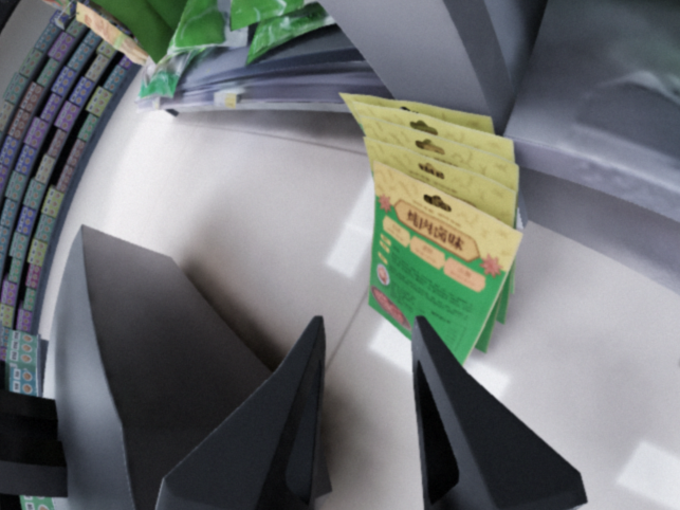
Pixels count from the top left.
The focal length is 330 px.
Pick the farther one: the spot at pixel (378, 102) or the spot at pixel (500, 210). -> the spot at pixel (378, 102)
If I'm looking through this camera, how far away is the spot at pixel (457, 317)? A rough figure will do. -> around 9 in
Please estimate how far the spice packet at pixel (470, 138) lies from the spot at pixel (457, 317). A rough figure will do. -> around 5 in
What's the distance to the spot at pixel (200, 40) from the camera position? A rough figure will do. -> around 16 in
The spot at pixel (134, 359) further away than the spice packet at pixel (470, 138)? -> yes
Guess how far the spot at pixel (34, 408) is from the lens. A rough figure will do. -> around 12 in
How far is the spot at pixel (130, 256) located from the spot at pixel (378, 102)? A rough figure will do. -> around 19 in
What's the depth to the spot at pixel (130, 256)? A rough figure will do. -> around 19 in
